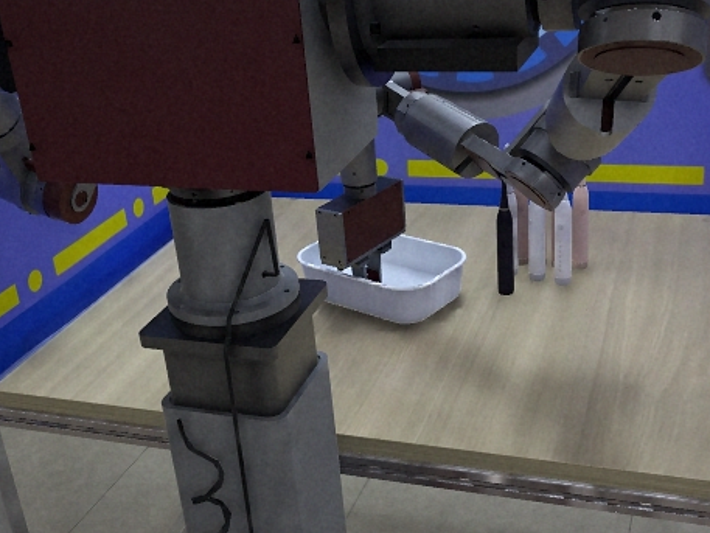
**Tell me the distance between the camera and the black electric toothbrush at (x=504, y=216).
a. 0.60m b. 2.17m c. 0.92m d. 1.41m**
d

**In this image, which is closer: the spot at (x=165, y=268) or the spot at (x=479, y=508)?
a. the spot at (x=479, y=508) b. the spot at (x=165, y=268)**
b

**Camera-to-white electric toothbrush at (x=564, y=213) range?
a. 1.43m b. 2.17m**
a

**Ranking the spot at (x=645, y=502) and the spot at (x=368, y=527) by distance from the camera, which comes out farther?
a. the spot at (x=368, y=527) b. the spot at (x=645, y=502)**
a

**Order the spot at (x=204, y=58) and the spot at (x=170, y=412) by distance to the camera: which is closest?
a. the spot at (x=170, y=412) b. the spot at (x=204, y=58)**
b

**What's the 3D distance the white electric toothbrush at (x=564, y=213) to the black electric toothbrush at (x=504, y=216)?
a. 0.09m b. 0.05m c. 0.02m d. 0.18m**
a

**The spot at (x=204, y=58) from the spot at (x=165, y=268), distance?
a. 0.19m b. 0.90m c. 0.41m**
b

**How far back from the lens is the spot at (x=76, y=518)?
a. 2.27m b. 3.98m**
a

